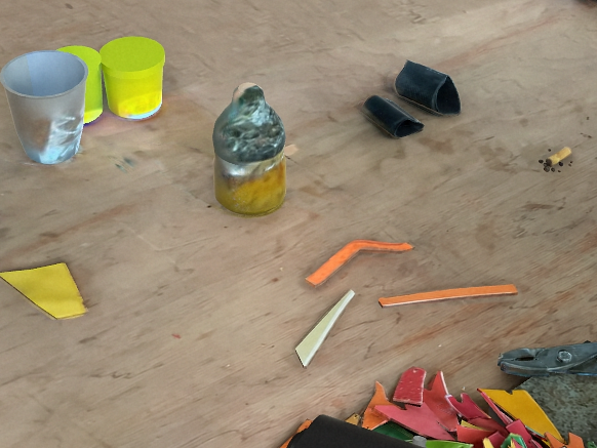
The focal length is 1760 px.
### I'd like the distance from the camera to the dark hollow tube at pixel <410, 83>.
1.58 m.

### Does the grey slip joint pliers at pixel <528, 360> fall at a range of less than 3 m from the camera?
Yes.

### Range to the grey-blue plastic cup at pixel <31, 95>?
1.45 m.

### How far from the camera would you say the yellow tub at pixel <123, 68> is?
1.53 m.

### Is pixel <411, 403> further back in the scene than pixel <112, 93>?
No.

